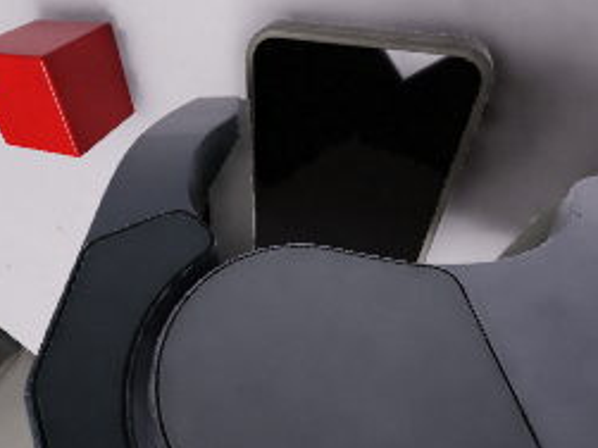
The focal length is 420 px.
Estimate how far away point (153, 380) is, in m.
0.051
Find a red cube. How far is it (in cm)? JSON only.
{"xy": [44, 106], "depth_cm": 15.2}
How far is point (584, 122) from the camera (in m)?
0.126
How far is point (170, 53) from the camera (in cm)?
16.6
